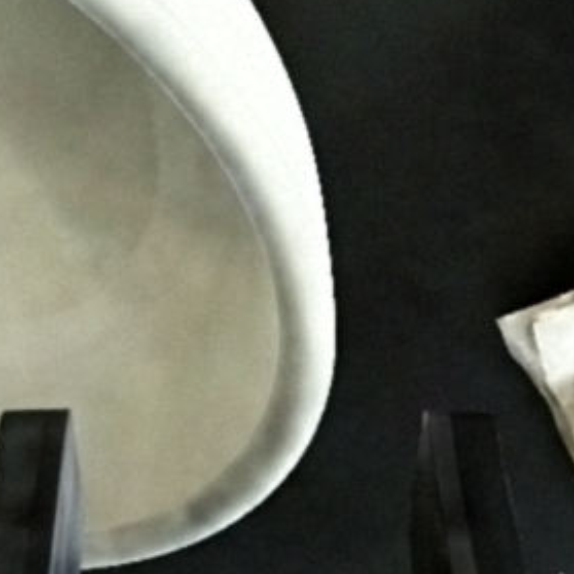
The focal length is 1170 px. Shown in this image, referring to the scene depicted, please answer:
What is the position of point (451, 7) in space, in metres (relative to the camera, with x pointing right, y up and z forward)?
(0.025, 0.042, 0.175)

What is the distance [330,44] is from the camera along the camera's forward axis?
0.184 m

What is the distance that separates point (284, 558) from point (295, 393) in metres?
0.157

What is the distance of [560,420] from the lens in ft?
0.757

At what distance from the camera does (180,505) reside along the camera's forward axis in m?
0.171

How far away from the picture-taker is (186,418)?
181mm

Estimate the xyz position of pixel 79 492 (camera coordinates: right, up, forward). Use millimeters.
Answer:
(-23, -23, 131)

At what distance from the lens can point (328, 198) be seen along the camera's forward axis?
0.679 feet

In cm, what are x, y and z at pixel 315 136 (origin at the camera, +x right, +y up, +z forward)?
(0.5, 2.5, 19.7)

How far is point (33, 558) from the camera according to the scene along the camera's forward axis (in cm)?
10.9

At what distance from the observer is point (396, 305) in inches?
8.77

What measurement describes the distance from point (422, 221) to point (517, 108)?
0.096 feet

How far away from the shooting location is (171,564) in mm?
305

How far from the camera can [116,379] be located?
198mm
